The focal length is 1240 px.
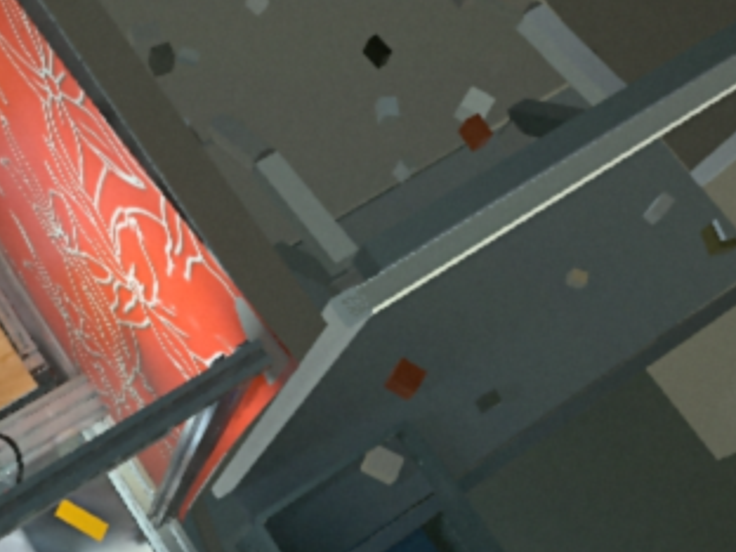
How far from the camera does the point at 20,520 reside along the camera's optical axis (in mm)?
1166

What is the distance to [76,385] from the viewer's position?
2.18 m

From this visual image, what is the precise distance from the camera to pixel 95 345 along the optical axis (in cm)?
197.6

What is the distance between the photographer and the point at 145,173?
1346 millimetres

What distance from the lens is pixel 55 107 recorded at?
148.1cm

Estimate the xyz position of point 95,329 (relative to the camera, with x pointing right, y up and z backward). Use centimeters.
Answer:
(-43.3, -8.5, -191.3)

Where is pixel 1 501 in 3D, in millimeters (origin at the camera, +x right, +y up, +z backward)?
(-353, -217, -1159)

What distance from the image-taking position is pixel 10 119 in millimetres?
1686

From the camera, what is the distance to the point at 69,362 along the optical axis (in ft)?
7.32

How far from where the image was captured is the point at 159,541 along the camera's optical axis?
213.2 cm

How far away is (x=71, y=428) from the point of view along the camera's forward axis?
7.060ft
